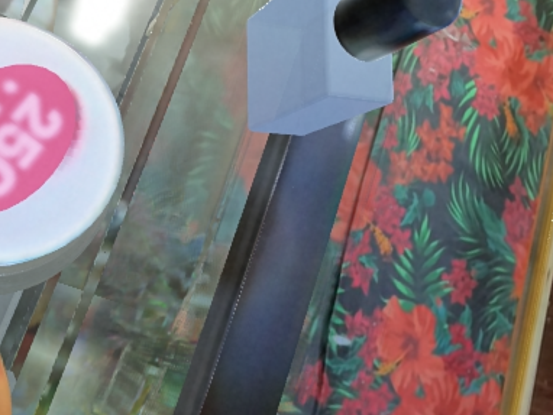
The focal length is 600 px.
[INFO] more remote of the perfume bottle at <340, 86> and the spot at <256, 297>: spot at <256, 297>
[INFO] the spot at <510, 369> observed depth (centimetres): 160.9
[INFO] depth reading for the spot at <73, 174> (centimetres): 9.5
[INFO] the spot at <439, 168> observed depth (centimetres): 155.7
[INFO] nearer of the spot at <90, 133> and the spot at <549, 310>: spot at <90, 133>
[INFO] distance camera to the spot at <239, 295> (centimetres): 24.2
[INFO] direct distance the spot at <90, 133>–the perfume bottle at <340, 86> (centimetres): 11.4
